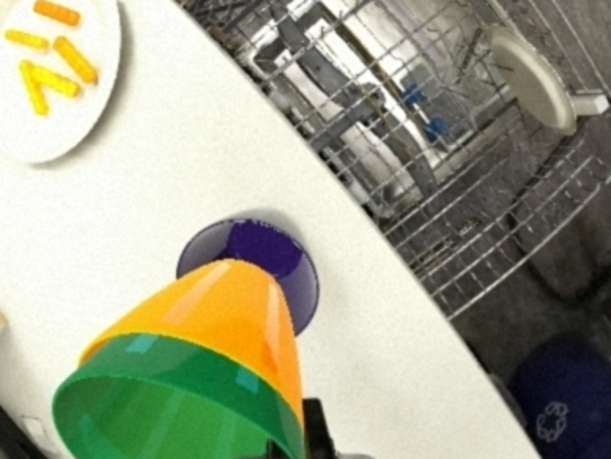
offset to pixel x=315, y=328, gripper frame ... Right: 2.8 centimetres, down: 3.6 centimetres, forward: 17.0 centimetres.
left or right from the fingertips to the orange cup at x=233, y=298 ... Left.
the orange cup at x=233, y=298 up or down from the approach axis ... Up.
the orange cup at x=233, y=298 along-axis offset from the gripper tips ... 1.2 centimetres.
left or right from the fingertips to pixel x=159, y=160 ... Left.
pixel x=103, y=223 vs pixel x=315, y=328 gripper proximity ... Pixel x=315, y=328.
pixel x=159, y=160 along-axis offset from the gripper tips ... 16.2 centimetres.
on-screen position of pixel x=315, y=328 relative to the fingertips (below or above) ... Above.
